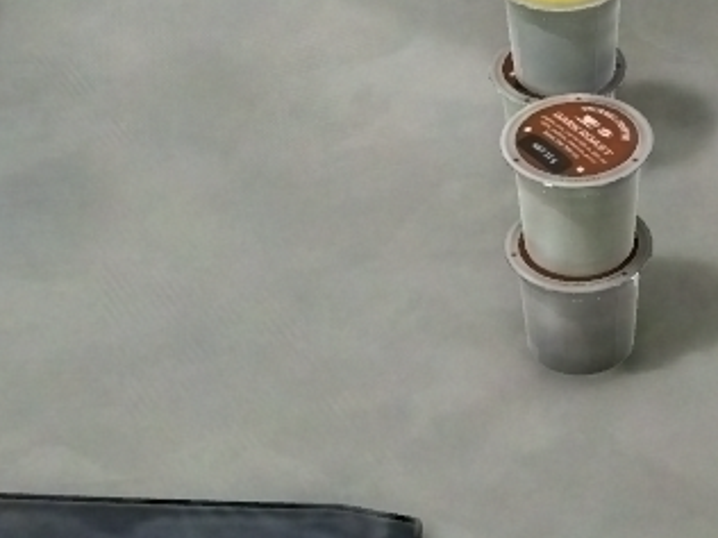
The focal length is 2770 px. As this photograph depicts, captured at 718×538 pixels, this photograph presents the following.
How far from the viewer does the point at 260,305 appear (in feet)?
3.292

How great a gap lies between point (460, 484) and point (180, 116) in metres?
0.238

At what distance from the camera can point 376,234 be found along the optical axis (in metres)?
1.029

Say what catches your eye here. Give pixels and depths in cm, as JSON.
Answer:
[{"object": "white coffee pod", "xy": [571, 162], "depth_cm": 90.7}]

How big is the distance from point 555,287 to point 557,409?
4.7cm

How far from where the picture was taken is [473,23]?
3.701 feet

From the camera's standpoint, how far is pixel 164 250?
103.1cm

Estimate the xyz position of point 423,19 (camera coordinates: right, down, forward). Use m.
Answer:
(0.026, -0.102, 1.133)

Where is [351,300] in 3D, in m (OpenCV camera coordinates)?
(-0.003, 0.011, 1.002)

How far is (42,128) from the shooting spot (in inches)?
43.10

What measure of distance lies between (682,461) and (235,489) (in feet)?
0.491

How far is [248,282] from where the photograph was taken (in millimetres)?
1013

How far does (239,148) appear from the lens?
3.528ft

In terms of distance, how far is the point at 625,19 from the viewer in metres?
1.123
